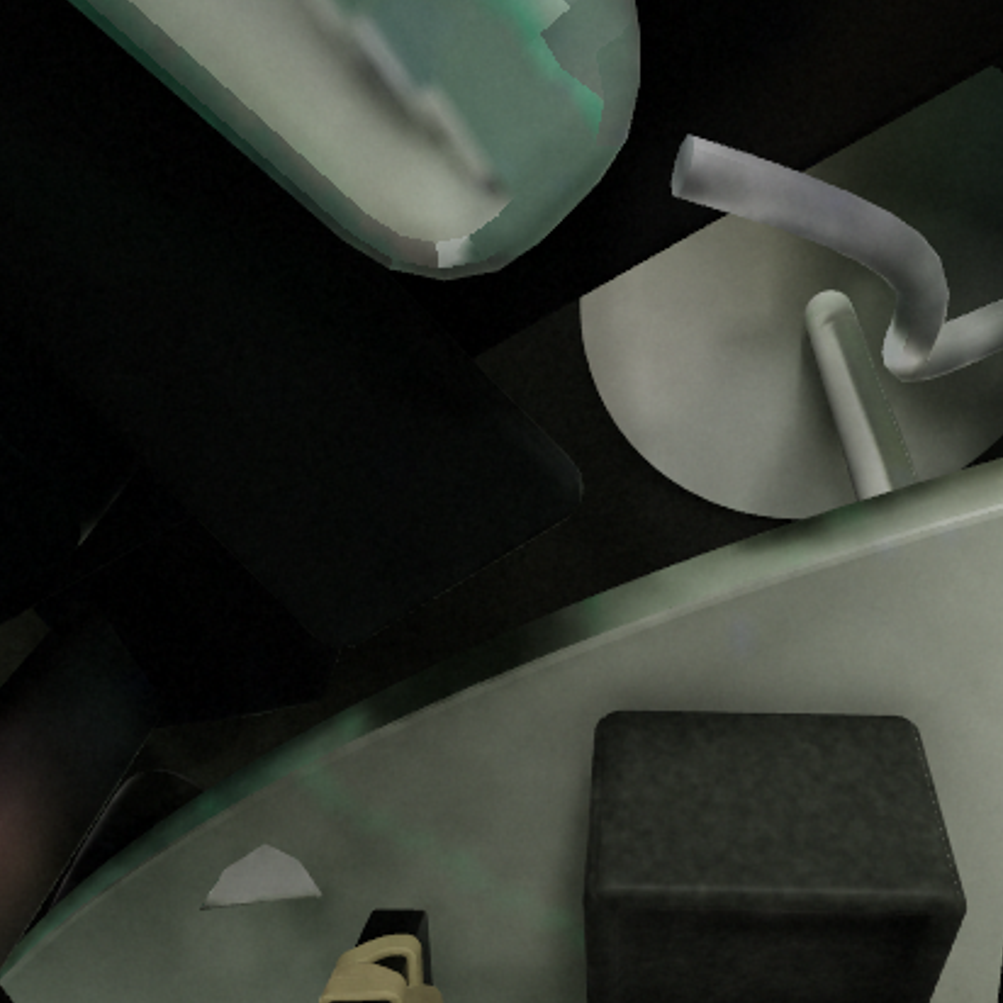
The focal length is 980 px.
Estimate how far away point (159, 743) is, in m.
1.76
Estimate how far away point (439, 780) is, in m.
0.16
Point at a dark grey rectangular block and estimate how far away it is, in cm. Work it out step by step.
Pixel: (772, 921)
Endpoints: (587, 975), (936, 982)
Span in pixels = sqrt((936 - 587)^2 + (982 - 975)^2) = 349 px
Actual span ≈ 4.7 cm
Depth = focal length * actual span / span in pixels = 980 * 4.7 / 349 = 13.2 cm
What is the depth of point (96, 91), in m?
0.07
